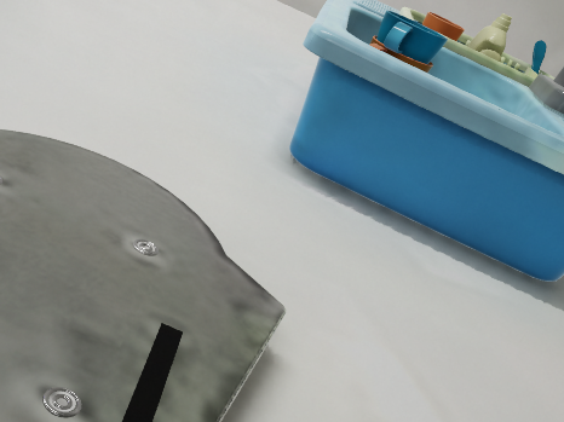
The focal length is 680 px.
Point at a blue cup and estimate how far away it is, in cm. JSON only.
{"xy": [395, 35], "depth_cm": 55.1}
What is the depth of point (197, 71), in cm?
61.1
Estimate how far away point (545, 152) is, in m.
0.43
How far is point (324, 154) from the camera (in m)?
0.48
